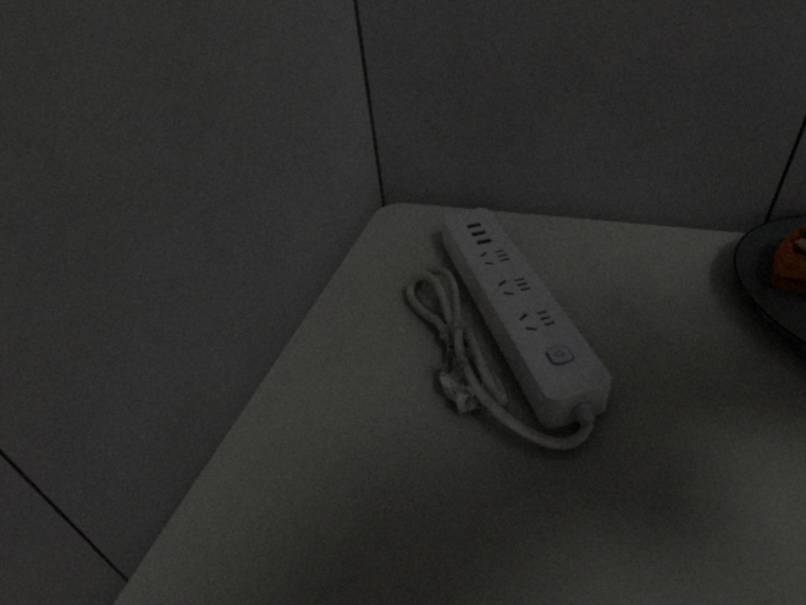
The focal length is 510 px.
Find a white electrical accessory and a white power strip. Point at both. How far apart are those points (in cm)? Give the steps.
White electrical accessory: pixel (470, 366), depth ≈ 35.6 cm
White power strip: pixel (530, 322), depth ≈ 37.2 cm
Difference in the image plane ≈ 5.2 cm
Depth difference = 37.2 - 35.6 = 1.6 cm
Straight-line distance = √(difference in the image plane² + depth difference²) = √(5.2² + 1.6²) = 5.4 cm
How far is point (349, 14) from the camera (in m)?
0.454
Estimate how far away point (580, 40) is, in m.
0.446
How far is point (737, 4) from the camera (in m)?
0.409
